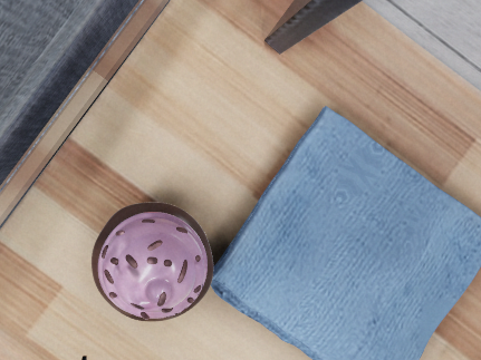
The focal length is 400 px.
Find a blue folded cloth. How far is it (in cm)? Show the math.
Position in the image: (409, 245)
Endpoints: (262, 194), (445, 316)
Apparent size = √((445 - 262)² + (316 - 194)²) = 220 px
True size ≈ 10.7 cm
Distance from the camera = focal length × true size / apparent size = 400 × 10.7 / 220 = 19.5 cm
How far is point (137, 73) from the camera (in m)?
0.196
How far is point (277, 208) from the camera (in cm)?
18.9
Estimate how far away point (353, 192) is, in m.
0.190
